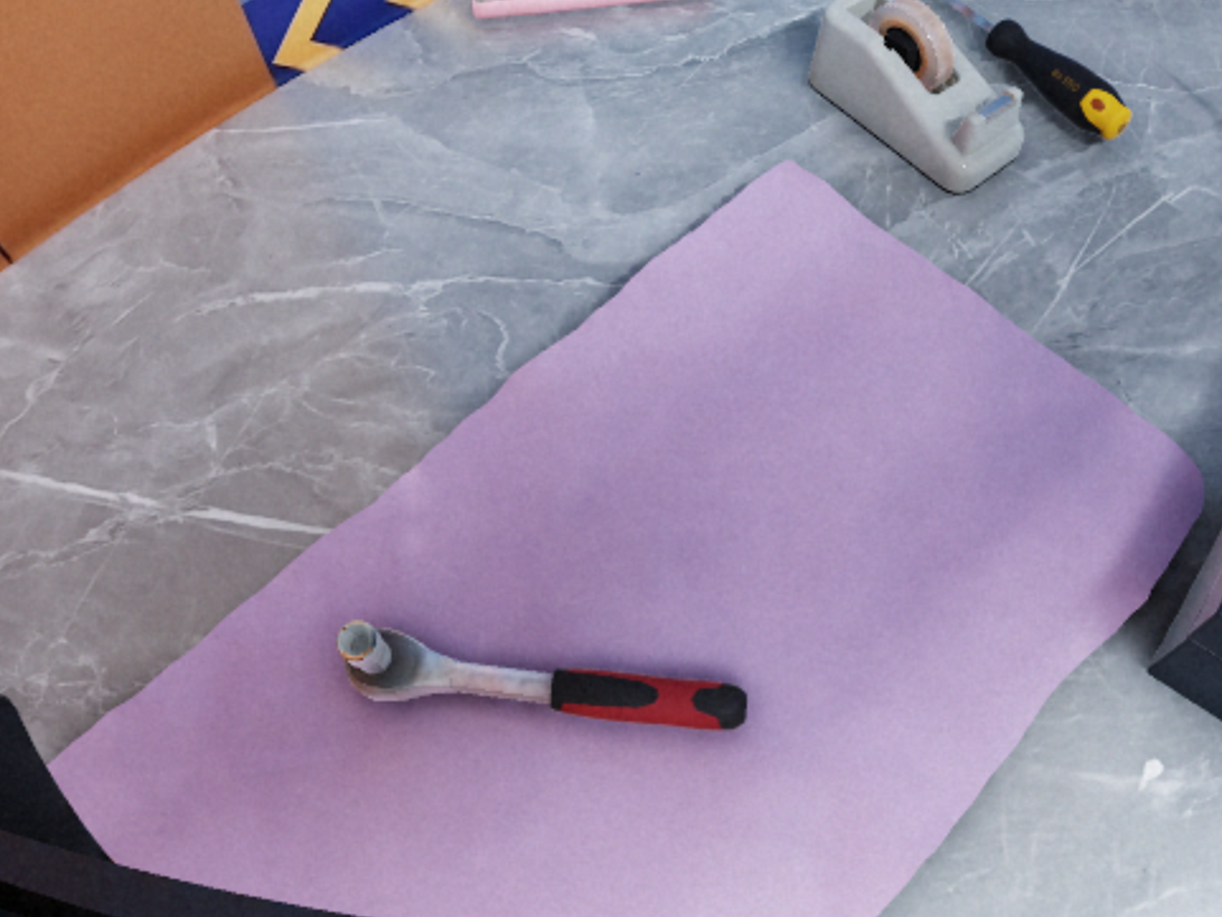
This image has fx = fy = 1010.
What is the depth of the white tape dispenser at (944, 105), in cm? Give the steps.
True size ~ 12.5 cm
Endpoints: (823, 11), (1014, 159)
Apparent size = sqrt((1014 - 823)**2 + (159 - 11)**2) = 242 px
Depth = focal length * true size / apparent size = 1010 * 12.5 / 242 = 52.2 cm
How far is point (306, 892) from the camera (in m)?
0.314
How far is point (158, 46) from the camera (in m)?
0.497
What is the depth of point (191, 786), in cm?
33.3
